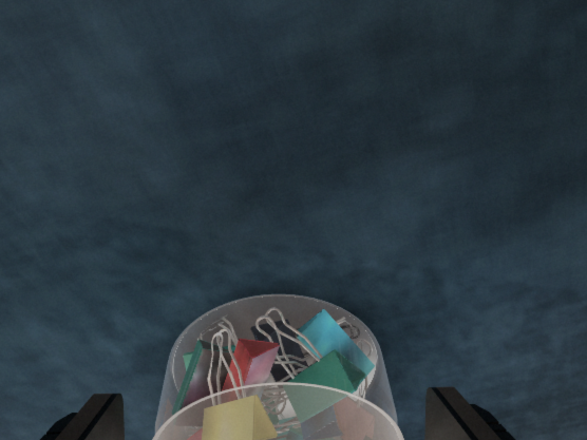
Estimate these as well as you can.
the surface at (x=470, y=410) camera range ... 12.3 cm
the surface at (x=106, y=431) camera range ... 12.4 cm
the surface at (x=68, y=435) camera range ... 11.2 cm
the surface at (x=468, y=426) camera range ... 11.5 cm
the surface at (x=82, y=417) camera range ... 12.0 cm
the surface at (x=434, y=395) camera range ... 13.4 cm
